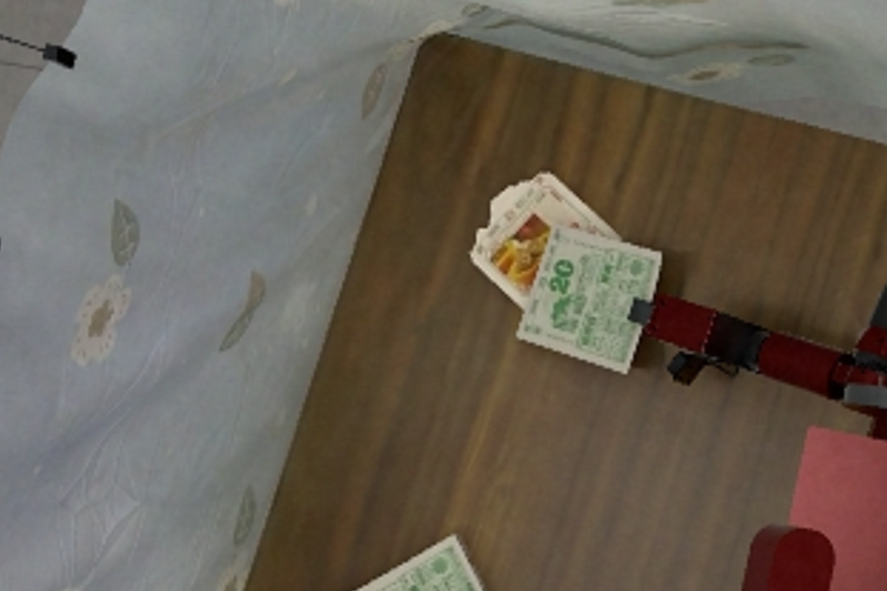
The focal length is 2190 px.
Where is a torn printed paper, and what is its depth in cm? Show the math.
Pixel: (509, 258)
Edge pixels: (496, 282), (578, 199)
Size in pixels = sqrt((578 - 496)**2 + (282 - 199)**2) = 117 px
Physical size ~ 12.4 cm
Distance = focal length * physical size / size in pixels = 2190 * 12.4 / 117 = 232.1 cm
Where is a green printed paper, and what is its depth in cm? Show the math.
Pixel: (568, 275)
Edge pixels: (570, 356), (609, 240)
Size in pixels = sqrt((609 - 570)**2 + (356 - 240)**2) = 122 px
Physical size ~ 12.6 cm
Distance = focal length * physical size / size in pixels = 2190 * 12.6 / 122 = 226.2 cm
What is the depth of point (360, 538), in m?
2.32
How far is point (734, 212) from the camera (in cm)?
225.5
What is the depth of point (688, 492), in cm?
222.4
